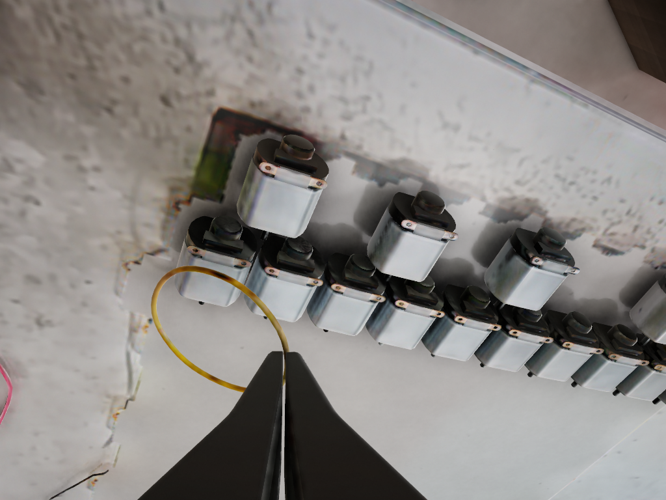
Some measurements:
the small motor near column 540, row 273 depth estimate (mm): 140
depth to the yellow rubber band near column 161, row 331 (mm): 134
dist the small motor near column 540, row 273 to the yellow rubber band near column 161, row 331 (mm): 107
more distant of pixel column 314, row 497 / pixel column 291, row 314: pixel column 291, row 314
distance camera to pixel column 466, row 349 (mm): 157
